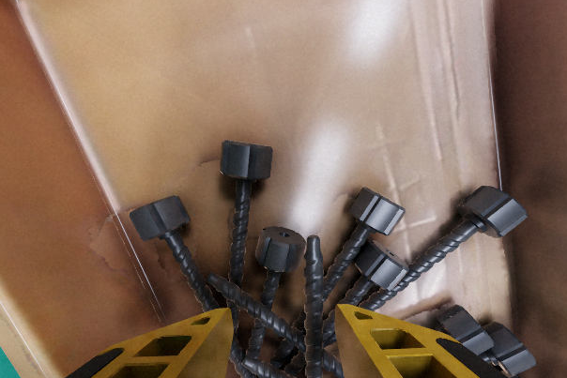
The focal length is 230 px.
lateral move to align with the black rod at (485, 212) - 10.2 cm right
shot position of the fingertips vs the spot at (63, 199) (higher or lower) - lower
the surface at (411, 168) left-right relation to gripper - right
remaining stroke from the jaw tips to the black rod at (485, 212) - 3.4 cm
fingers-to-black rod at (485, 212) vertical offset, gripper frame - 3.0 cm up
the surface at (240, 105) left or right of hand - left
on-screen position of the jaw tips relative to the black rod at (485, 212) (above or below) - below
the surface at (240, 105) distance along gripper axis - 6.8 cm
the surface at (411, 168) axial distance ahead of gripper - 6.0 cm
